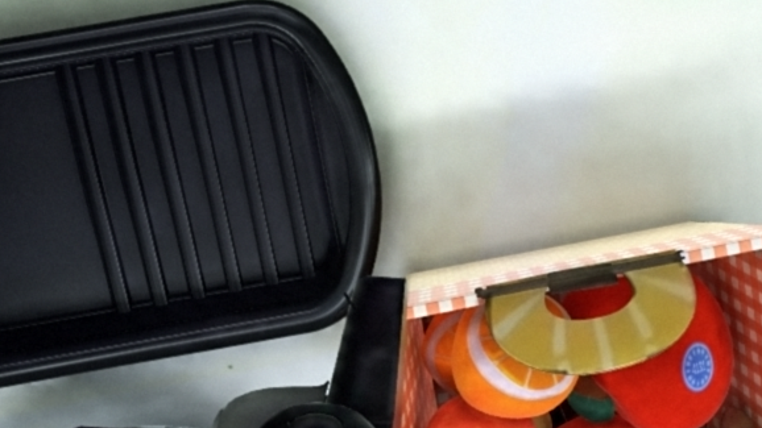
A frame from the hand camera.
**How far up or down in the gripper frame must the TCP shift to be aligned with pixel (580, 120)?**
The up/down move of the end effector in its own frame that lines it up with pixel (580, 120) is 83 millimetres down.

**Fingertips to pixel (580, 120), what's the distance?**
Right now, pixel (580, 120) is 390 millimetres from the gripper tips.

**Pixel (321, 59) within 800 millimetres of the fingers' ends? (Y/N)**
Y

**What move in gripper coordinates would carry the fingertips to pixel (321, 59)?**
The TCP reaches pixel (321, 59) after a tool-frame translation of 89 millimetres left, 44 millimetres down and 343 millimetres forward.

